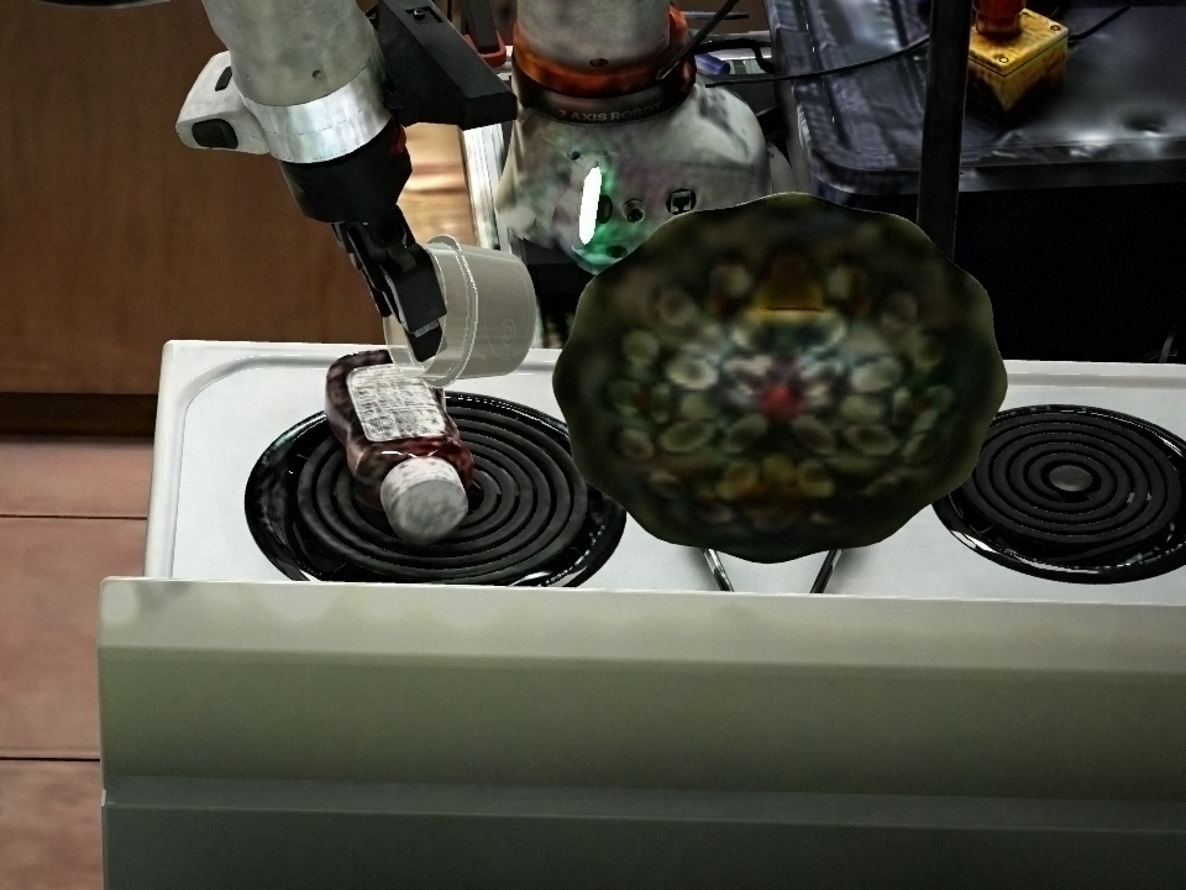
depth check: the multicolored scalloped disc vs the sauce bottle at (386, 427), which is farther
the sauce bottle
Give your best guess for how wide the multicolored scalloped disc is.
roughly 0.22 m
i need the depth for the burner at (436, 572)
roughly 3.18 m
